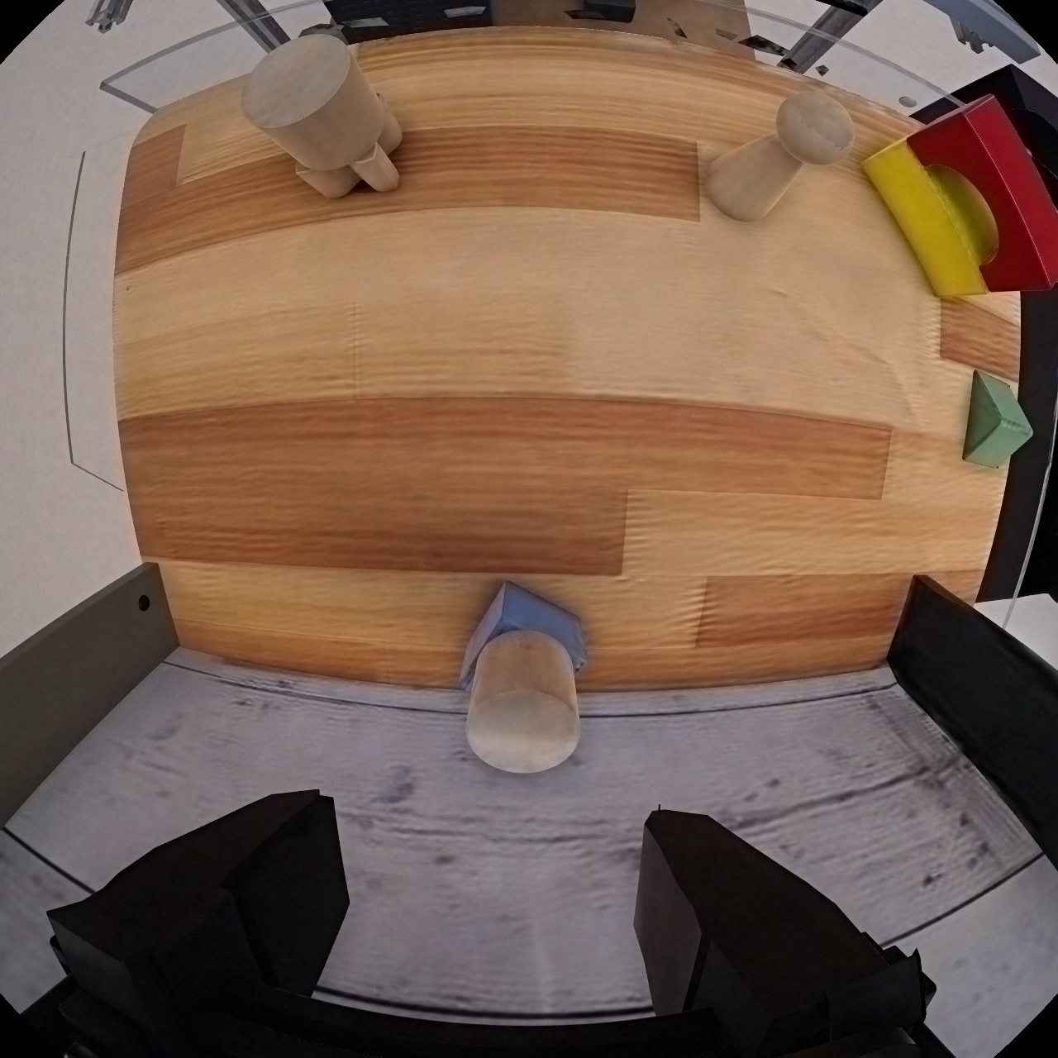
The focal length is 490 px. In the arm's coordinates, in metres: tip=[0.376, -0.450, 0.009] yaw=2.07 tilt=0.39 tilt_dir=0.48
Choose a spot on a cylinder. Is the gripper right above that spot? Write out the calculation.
Cylinder: at (505, 731)
Going straight down, the gripper lands at: (501, 710)
Error right in the picture ≈ 0.002 m
Error up in the picture ≈ -0.008 m
Picture right, in the arm's axes = (cos(yaw), sin(yaw)) = (cos(2.07), sin(2.07)) = (-0.479, 0.878)
Picture up, in the arm's axes = (-sin(yaw), cos(yaw)) = (-0.878, -0.479)
Move = error right × picture right + error up × picture up = 0.002 × (-0.479, 0.878) + (-0.008) × (-0.878, -0.479) = (0.006, 0.006) m
Target = tip + move = (0.376, -0.450) + (0.006, 0.006) = (0.382, -0.444) m
Distance to move = √(0.006² + 0.006²) = 0.008 m
Lined up (within 0.02 m)? 0.008 < 0.02, so yes
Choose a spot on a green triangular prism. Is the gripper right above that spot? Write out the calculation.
Green triangular prism: at (988, 437)
Going straight down, the gripper lands at: (501, 710)
Error right in the picture ≈ 0.194 m
Error up in the picture ≈ 0.070 m
Picture right, in the arm's axes = (cos(yaw), sin(yaw)) = (cos(2.07), sin(2.07)) = (-0.479, 0.878)
Picture up, in the arm's axes = (-sin(yaw), cos(yaw)) = (-0.878, -0.479)
Move = error right × picture right + error up × picture up = 0.194 × (-0.479, 0.878) + 0.070 × (-0.878, -0.479) = (-0.154, 0.137) m
Target = tip + move = (0.376, -0.450) + (-0.154, 0.137) = (0.222, -0.313) m
Distance to move = √((-0.154)² + 0.137²) = 0.206 m
Lined up (within 0.02 m)? 0.206 ≥ 0.02, so no
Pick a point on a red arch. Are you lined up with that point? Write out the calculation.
Red arch: at (1008, 271)
Going straight down, the gripper lands at: (501, 710)
Error right in the picture ≈ 0.163 m
Error up in the picture ≈ 0.128 m
Picture right, in the arm's axes = (cos(yaw), sin(yaw)) = (cos(2.07), sin(2.07)) = (-0.479, 0.878)
Picture up, in the arm's axes = (-sin(yaw), cos(yaw)) = (-0.878, -0.479)
Move = error right × picture right + error up × picture up = 0.163 × (-0.479, 0.878) + 0.128 × (-0.878, -0.479) = (-0.190, 0.082) m
Target = tip + move = (0.376, -0.450) + (-0.190, 0.082) = (0.186, -0.368) m
Distance to move = √((-0.190)² + 0.082²) = 0.207 m
Lined up (within 0.02 m)? 0.207 ≥ 0.02, so no
